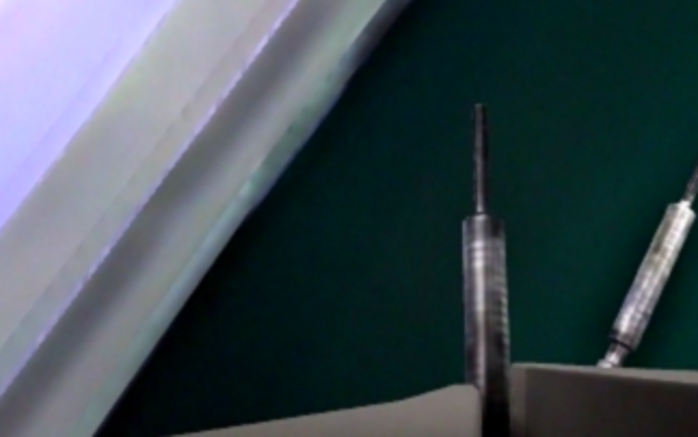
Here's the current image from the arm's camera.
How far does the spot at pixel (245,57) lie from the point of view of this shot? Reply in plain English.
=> Approximately 164 mm.
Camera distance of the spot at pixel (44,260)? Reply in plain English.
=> That's 158 mm.
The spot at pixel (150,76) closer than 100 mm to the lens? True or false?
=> False
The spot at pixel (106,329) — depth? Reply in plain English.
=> Estimated at 180 mm.
